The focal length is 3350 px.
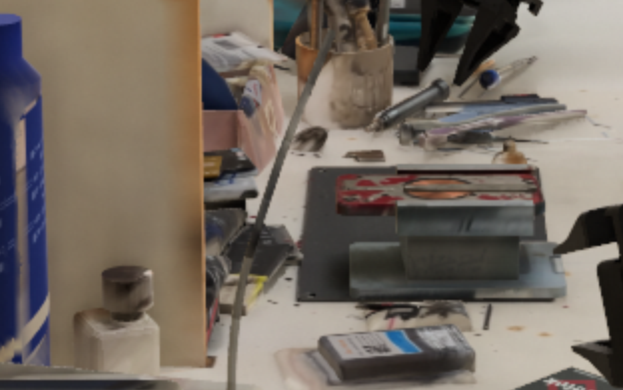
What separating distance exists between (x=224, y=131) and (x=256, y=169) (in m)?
0.134

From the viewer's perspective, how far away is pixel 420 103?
294.3cm

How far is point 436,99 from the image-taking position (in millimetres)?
2967

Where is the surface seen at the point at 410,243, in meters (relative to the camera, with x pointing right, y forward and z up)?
(0.074, 2.500, -0.036)

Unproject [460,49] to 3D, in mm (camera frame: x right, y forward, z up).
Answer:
(139, 3125, 136)

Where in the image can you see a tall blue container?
(20, 305)

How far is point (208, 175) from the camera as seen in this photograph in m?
2.630

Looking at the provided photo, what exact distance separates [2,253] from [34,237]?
0.080ft

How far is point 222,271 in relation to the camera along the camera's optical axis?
242.2 cm

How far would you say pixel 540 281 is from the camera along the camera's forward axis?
8.226 feet

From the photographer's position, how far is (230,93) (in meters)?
2.797

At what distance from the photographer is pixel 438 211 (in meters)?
2.475

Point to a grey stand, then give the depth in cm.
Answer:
(482, 239), 249.9 cm

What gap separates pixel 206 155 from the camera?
269.0 centimetres

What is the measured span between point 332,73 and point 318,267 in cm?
36.6
